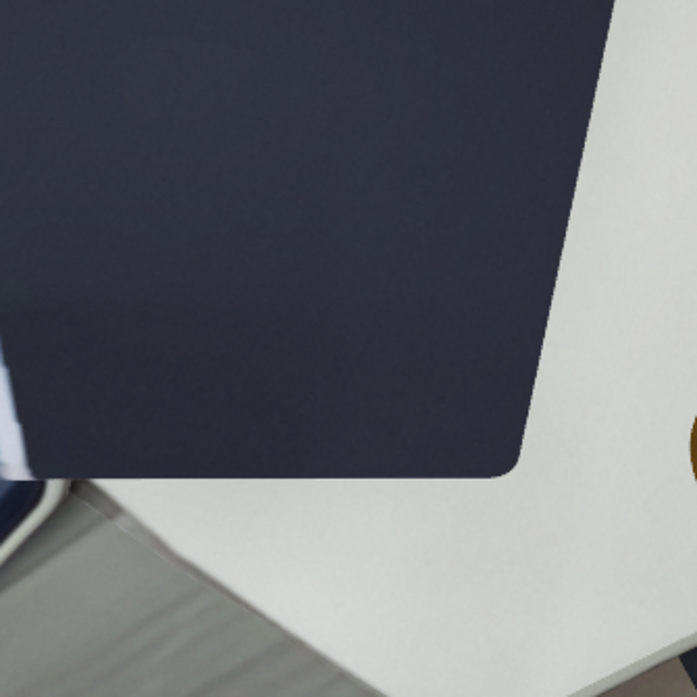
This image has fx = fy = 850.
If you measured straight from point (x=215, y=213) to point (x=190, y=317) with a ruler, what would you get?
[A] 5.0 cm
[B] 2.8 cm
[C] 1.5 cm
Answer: [C] 1.5 cm
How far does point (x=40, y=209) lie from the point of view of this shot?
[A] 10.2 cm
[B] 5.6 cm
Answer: [A] 10.2 cm
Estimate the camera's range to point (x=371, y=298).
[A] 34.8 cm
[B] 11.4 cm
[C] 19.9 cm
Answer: [B] 11.4 cm
